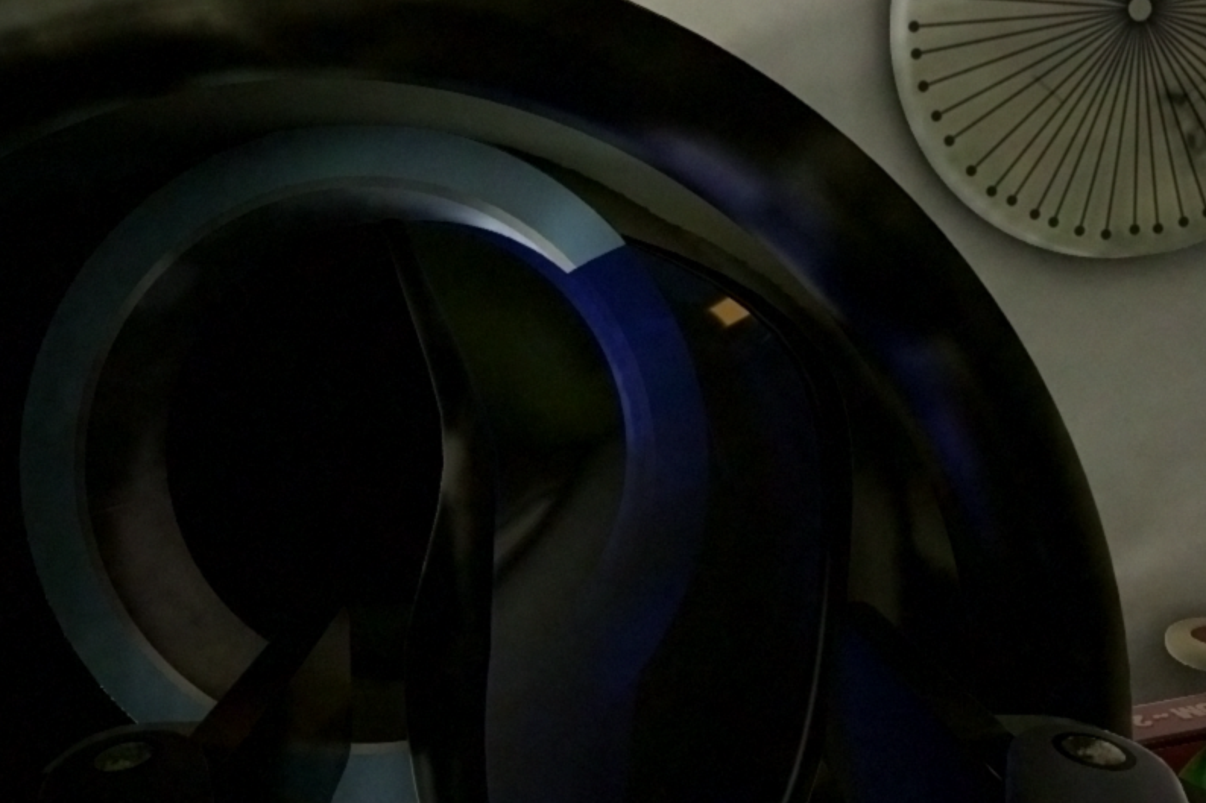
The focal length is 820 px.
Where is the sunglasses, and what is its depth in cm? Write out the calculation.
Location: (614, 436)
Edges: (432, 526), (853, 526)
Apparent size = 853 - 432 = 421 px
Physical size ≈ 5.3 cm
Distance = focal length · physical size / apparent size = 820 · 5.3 / 421 = 10.3 cm
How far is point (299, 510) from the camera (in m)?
0.145
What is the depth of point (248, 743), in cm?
7.4
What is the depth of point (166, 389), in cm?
13.2
